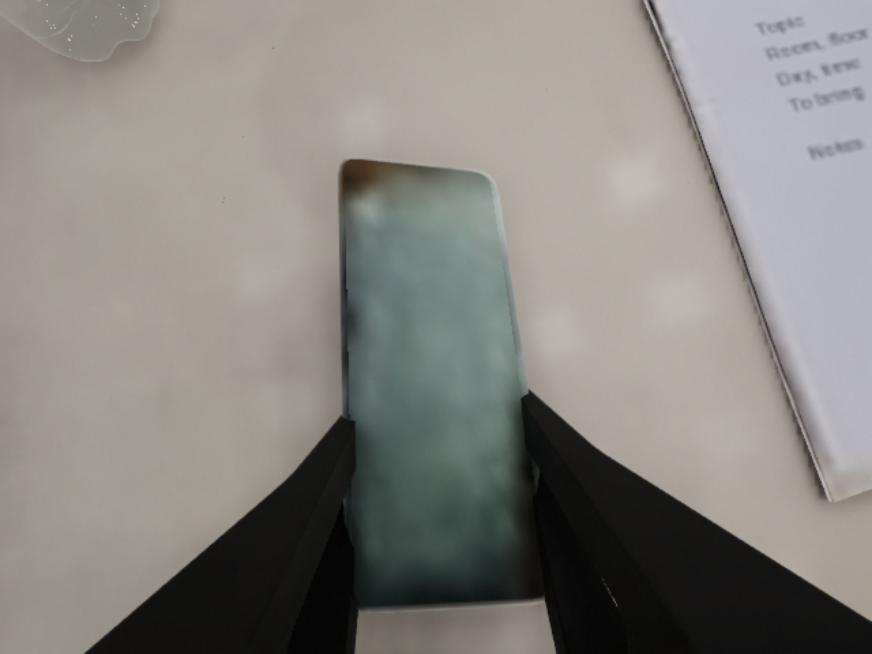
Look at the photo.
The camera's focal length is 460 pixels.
| the green rectangular block at (x=438, y=239) major axis length (meters) | 0.101 |
| estimated width of the green rectangular block at (x=438, y=239) (meters) | 0.042 |
| distance from camera to the green rectangular block at (x=438, y=239) (meters) | 0.111 |
